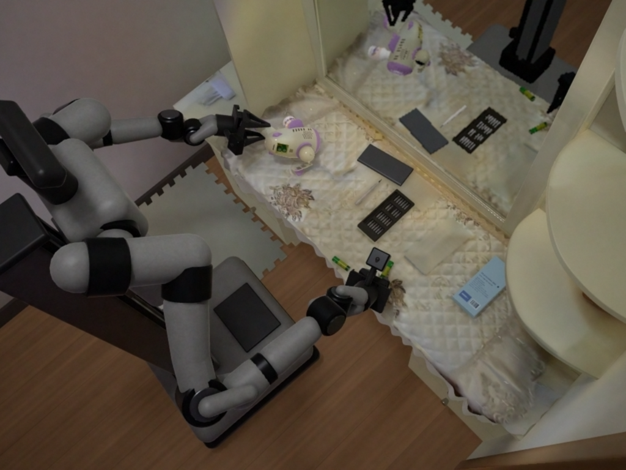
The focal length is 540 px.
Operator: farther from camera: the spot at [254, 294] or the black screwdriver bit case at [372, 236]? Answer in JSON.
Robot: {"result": "spot at [254, 294]"}
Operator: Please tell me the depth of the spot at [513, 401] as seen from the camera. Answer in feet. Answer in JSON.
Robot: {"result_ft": 3.9}
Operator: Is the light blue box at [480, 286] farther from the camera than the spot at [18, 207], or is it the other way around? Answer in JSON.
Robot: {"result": "light blue box at [480, 286]"}
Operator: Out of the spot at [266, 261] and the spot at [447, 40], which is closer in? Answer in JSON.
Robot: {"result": "spot at [447, 40]"}
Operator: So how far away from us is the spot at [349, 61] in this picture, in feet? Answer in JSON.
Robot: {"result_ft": 4.5}
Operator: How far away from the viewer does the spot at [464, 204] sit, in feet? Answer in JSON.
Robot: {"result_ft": 4.6}
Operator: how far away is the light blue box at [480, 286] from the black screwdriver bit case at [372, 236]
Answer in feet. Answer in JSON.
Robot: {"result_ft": 0.9}
